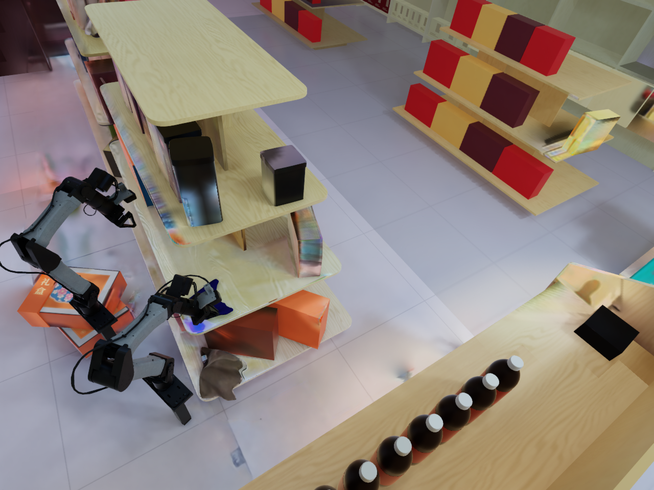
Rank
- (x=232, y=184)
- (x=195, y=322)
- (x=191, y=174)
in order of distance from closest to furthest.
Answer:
(x=191, y=174) → (x=195, y=322) → (x=232, y=184)

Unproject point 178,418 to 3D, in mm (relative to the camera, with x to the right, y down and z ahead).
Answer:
(-632, 738, 1597)

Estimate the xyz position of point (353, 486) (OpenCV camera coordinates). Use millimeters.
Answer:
(52, 465, 725)

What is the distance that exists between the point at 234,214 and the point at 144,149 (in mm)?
535

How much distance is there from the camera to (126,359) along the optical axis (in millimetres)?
990

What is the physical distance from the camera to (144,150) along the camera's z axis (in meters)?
1.507

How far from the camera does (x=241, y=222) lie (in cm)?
128.5

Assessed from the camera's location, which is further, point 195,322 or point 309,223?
point 309,223

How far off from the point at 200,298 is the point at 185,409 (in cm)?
55.0

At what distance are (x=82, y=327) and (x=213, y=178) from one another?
3.779 ft

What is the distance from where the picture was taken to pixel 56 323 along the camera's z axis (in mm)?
1725

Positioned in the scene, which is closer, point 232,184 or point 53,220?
point 53,220

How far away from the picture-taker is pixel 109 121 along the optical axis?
223.5 cm

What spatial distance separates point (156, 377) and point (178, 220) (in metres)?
0.539

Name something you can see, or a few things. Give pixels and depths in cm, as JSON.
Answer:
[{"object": "thin box", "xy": [300, 225], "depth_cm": 148.0}, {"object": "brown cloth", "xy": [217, 367], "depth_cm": 162.1}, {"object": "dark tea tin", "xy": [204, 207], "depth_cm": 120.5}]

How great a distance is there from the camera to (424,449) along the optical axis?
808 millimetres

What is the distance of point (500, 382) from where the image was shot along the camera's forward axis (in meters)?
0.912

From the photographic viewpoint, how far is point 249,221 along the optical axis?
1.292 metres
